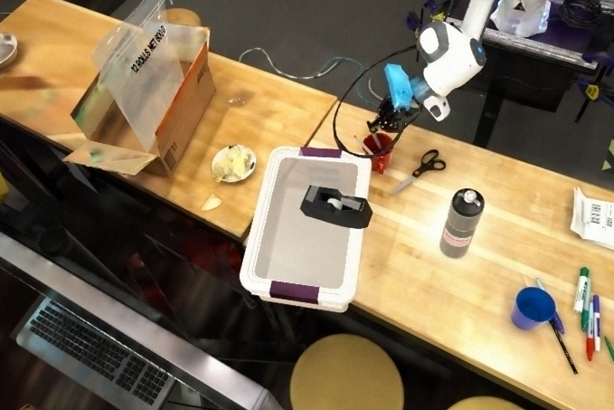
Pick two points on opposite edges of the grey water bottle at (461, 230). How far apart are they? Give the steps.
Actual size: about 7.1 cm
Endpoints: (444, 225), (474, 234)
Size in pixels = sqrt((474 - 444)^2 + (234 - 225)^2) = 31 px
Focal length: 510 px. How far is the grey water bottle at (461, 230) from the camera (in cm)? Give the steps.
Depth = focal length * actual size / size in pixels = 510 * 7.1 / 31 = 116.8 cm
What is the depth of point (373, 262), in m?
1.347
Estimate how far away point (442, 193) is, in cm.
142.8
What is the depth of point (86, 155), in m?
1.514
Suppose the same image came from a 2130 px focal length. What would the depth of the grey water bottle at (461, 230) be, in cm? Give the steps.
Depth = focal length * actual size / size in pixels = 2130 * 7.1 / 31 = 487.8 cm
